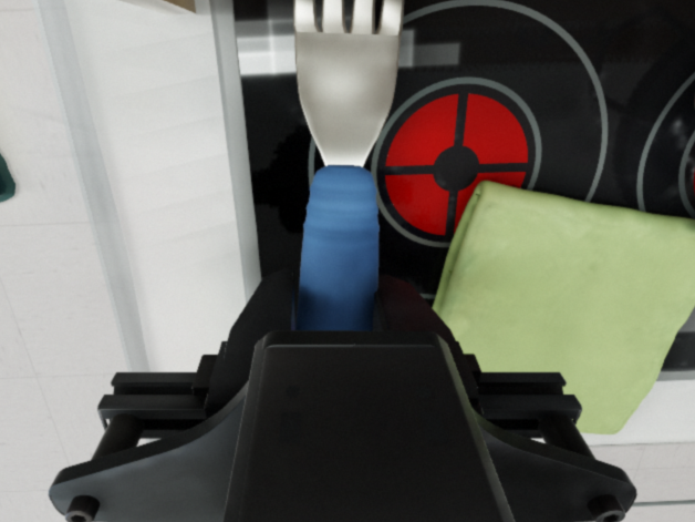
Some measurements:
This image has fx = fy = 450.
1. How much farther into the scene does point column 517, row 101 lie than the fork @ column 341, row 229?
By about 0.047 meters.
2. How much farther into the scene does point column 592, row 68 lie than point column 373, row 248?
By about 0.040 meters.
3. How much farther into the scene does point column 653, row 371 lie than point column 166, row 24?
By about 0.051 meters.
